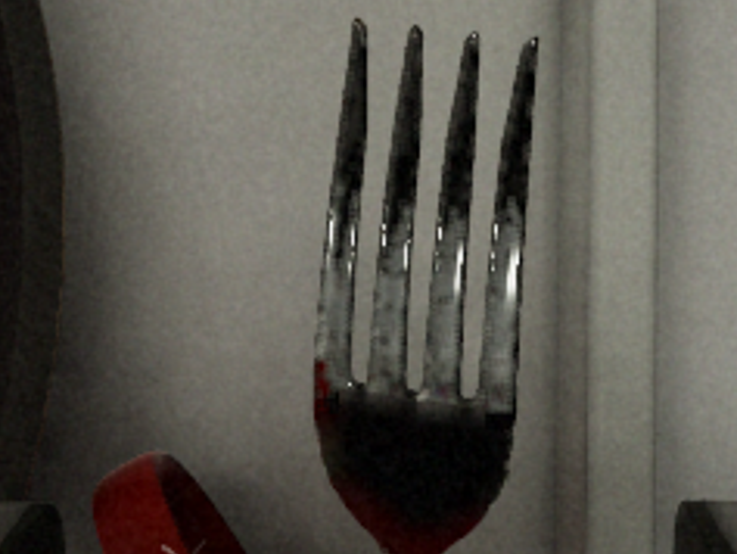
Depth-wise, of the fork at [443, 443] and the spot at pixel [54, 244], the nearer is the fork at [443, 443].
Out of the spot at pixel [517, 250] and the spot at pixel [281, 334], the one further from the camera is the spot at pixel [281, 334].
The picture puts the spot at pixel [334, 306] at a depth of 6.5 inches.
Comparing how far the spot at pixel [20, 524] and the spot at pixel [275, 253] are from the camera, the nearer is the spot at pixel [20, 524].
